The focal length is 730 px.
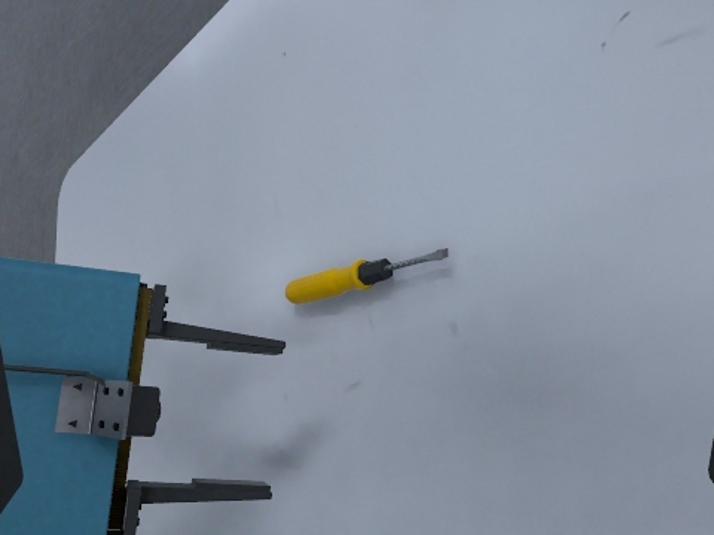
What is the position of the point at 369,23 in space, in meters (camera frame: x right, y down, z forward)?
(0.009, -0.171, 0.512)

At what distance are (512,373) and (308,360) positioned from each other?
0.164 meters

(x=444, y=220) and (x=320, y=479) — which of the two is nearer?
(x=444, y=220)

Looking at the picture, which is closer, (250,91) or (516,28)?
(516,28)

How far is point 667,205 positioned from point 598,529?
14.7cm

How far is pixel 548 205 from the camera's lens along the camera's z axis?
1.233ft

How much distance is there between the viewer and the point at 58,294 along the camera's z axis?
0.372m

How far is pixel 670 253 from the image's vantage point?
0.325 m

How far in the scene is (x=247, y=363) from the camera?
543 millimetres

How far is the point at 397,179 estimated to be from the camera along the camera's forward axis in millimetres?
462

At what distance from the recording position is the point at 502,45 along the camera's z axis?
0.419 metres

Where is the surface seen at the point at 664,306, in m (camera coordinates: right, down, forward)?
(0.134, 0.017, 0.322)

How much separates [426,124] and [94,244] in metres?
0.477

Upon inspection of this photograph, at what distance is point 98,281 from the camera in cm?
37.9

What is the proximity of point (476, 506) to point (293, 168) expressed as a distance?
28.2 centimetres

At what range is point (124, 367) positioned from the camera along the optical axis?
1.235 feet

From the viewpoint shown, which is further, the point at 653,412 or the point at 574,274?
the point at 574,274
